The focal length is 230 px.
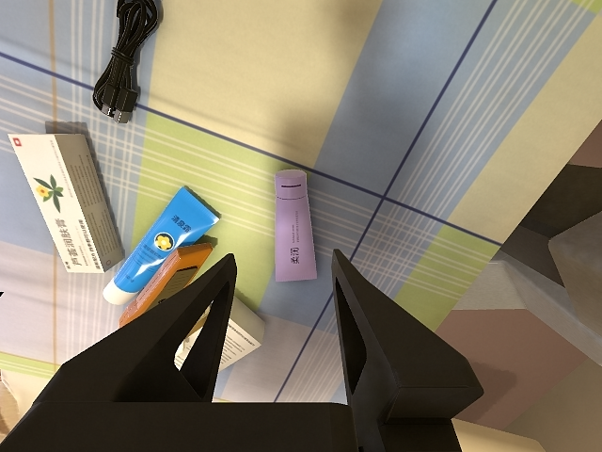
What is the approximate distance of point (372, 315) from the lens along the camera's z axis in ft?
0.224

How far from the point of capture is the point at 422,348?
5.6 centimetres

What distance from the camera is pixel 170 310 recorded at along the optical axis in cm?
7.6

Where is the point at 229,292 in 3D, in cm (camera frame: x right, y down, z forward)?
(-3.7, 3.4, 11.8)

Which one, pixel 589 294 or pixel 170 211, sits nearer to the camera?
pixel 170 211

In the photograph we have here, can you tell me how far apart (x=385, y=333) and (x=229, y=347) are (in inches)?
9.59

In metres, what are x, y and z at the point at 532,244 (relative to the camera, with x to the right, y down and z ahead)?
(0.323, 0.026, 0.319)

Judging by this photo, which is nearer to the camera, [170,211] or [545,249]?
[170,211]

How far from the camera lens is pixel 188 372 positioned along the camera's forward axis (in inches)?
3.85

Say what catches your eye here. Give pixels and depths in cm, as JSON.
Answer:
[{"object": "purple cream tube", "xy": [299, 263], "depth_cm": 23.8}, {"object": "white ointment carton", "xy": [71, 226], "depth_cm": 20.5}, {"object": "blue cream tube", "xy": [124, 286], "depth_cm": 22.8}]

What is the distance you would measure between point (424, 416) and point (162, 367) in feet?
0.240

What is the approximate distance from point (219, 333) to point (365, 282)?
7.1cm

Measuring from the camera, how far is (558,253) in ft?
0.811

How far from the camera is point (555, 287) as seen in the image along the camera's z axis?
425mm

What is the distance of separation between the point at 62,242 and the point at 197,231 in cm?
11.9

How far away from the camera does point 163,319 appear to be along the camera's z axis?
7.1cm

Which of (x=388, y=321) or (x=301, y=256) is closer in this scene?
(x=388, y=321)

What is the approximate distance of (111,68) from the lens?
0.577 ft
